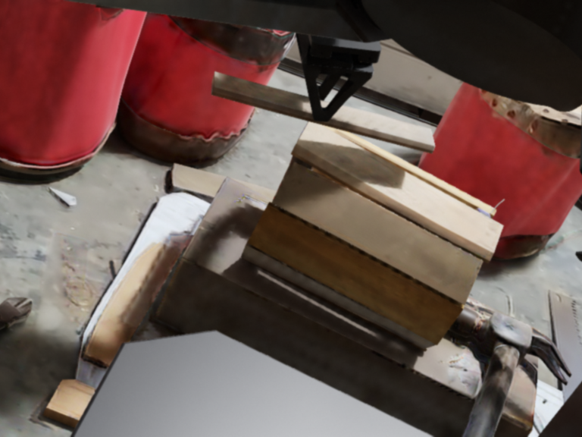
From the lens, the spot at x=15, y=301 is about 1.25 m away.
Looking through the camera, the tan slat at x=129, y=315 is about 1.30 m away.
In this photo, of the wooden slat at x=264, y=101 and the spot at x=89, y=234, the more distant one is the spot at x=89, y=234.
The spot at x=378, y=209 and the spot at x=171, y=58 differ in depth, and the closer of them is the spot at x=378, y=209.
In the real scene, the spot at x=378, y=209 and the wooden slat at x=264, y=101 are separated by 0.16 m, point to point.
